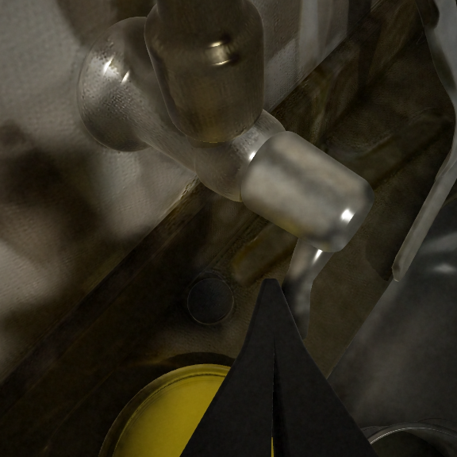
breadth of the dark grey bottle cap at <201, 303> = 3.0 cm
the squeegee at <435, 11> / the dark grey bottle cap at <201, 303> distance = 22.0 cm
